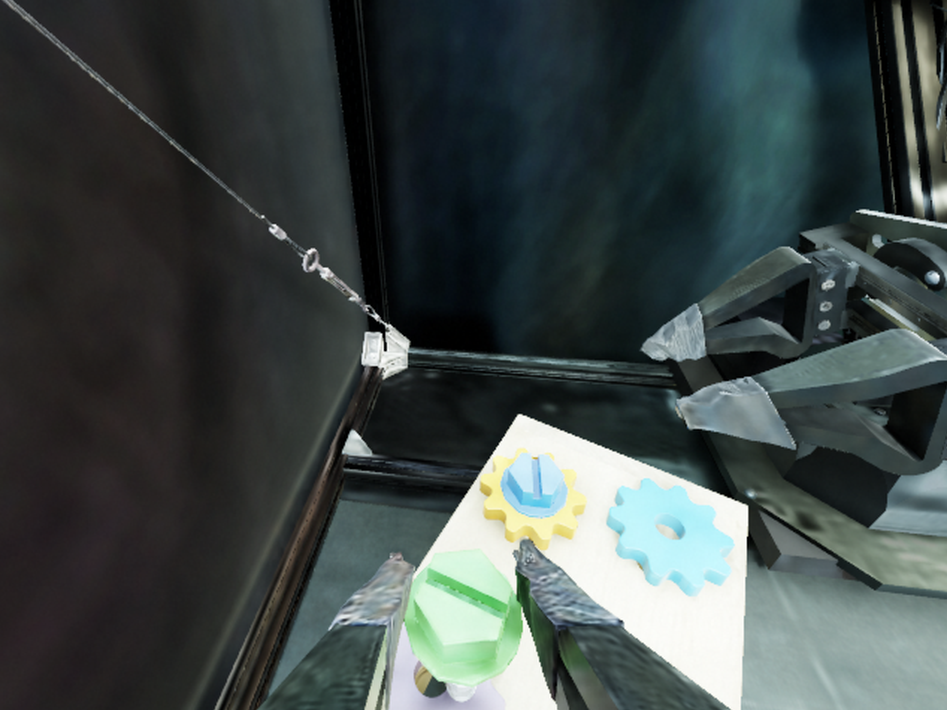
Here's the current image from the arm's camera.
Forward distance along the gripper's axis, fingertips to the blue gear located at (672, 511)?
0.071 metres
Forward distance along the gripper's axis, fingertips to the gear located at (513, 522)?
0.067 metres
Forward distance along the gripper's axis, fingertips to the blue headed bolt located at (528, 497)?
0.072 metres
left/right distance from the fingertips to the gear located at (513, 522)
right: 0.030 metres
Which way must you shift to be aligned with the blue headed bolt located at (528, 497): left or right?
right
